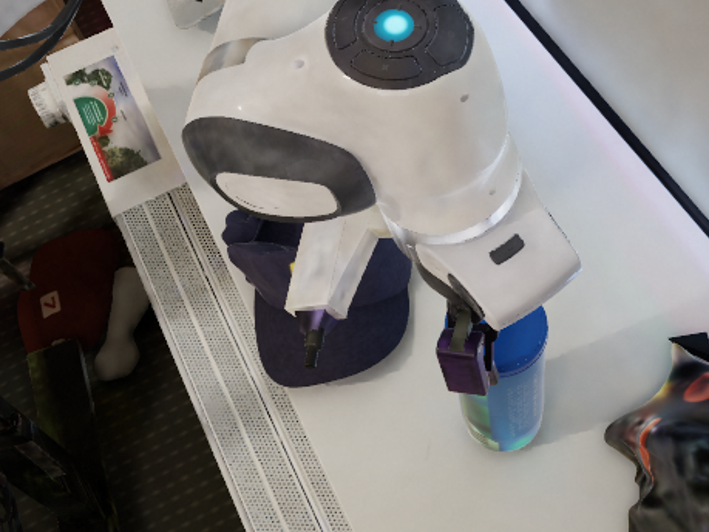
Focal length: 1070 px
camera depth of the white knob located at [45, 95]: 59.3 in
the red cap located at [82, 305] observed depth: 77.5 in
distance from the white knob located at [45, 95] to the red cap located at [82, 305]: 22.1 in
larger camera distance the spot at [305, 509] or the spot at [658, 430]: the spot at [305, 509]
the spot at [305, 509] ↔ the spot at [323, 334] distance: 21.9 in
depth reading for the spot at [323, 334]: 25.9 in
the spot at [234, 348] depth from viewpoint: 49.8 in
